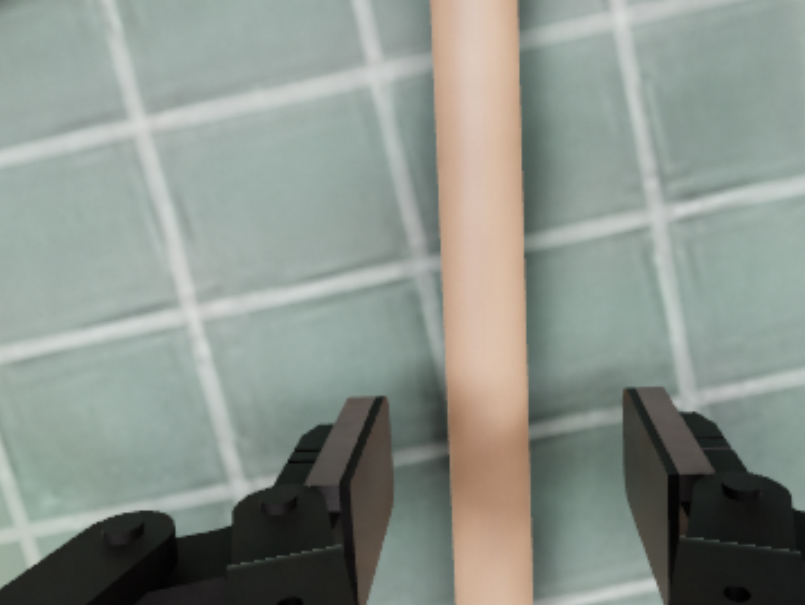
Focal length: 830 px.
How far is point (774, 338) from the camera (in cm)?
16.8
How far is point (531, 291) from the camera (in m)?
0.17
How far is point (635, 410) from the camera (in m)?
0.14
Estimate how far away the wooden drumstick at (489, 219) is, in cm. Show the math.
True size ≈ 1.5 cm
Edge pixels: (441, 221), (523, 219)
Apparent size = √((523 − 441)² + (221 − 219)²) = 82 px
Distance = focal length × true size / apparent size = 830 × 1.5 / 82 = 15.2 cm
